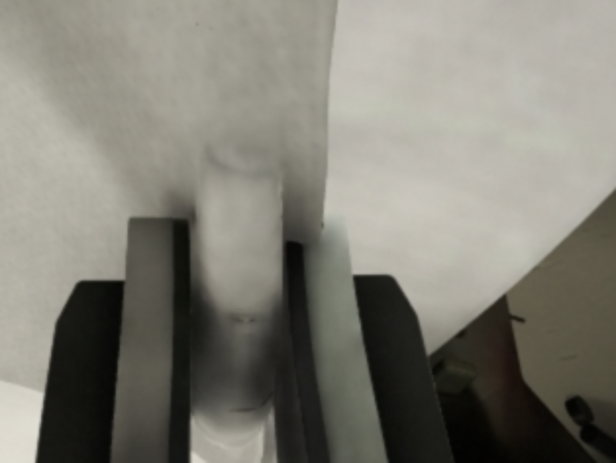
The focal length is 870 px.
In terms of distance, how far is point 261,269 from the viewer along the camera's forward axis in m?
0.082

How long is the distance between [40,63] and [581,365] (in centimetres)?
177.4

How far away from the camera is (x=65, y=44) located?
0.093m

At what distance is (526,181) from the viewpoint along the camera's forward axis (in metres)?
0.221

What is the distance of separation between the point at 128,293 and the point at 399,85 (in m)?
0.119

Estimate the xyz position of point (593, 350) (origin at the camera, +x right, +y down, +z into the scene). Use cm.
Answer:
(52.0, 21.5, 172.9)

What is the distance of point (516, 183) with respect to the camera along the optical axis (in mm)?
221

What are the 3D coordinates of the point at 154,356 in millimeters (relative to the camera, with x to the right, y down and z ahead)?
(-14, 11, 80)

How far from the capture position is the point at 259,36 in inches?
3.07

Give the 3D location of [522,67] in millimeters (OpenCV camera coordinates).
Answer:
(45, -35, 193)

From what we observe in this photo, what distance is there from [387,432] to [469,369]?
0.720ft

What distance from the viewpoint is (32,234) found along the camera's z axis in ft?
0.410

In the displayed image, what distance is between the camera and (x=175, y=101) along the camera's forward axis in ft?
0.275

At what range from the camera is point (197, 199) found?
0.086 metres

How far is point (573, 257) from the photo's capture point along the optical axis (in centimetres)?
150.7
